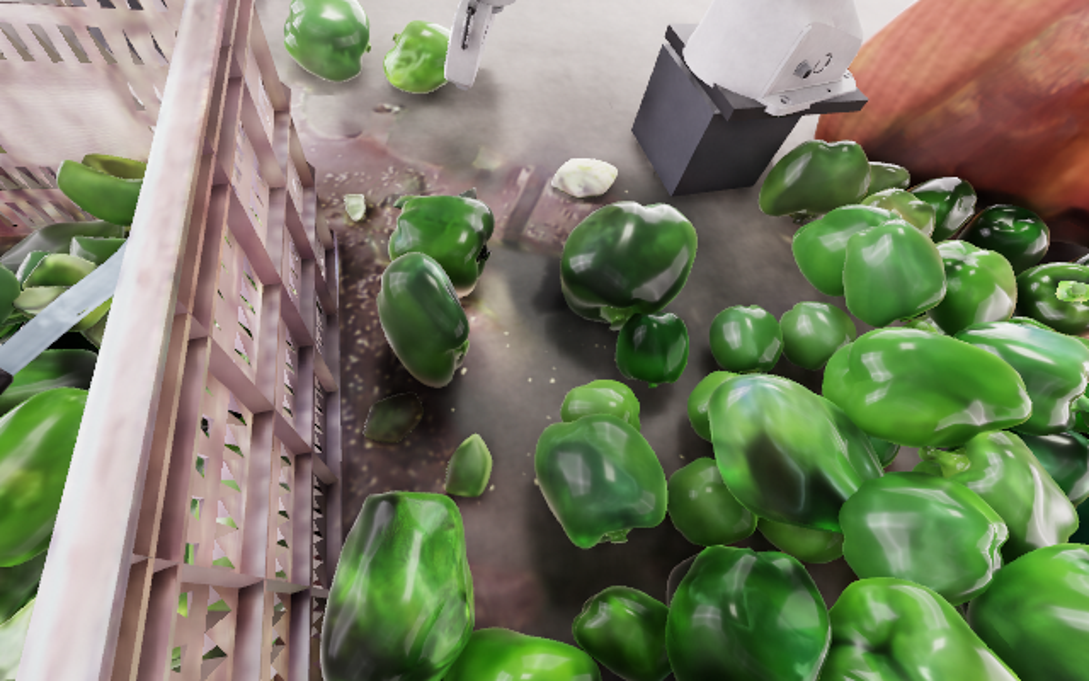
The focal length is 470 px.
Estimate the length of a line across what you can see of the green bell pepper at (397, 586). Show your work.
Real span: about 9.2 cm
Edge pixels: (332, 586), (472, 586)
Apparent span = 472 - 332 = 140 px
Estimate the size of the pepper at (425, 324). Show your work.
Real span: about 11.2 cm
Edge pixels: (393, 260), (452, 377)
Apparent span = sqrt((452 - 393)^2 + (377 - 260)^2) = 131 px
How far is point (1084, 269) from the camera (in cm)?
48.1
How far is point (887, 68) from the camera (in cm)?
64.8
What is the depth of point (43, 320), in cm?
31.0
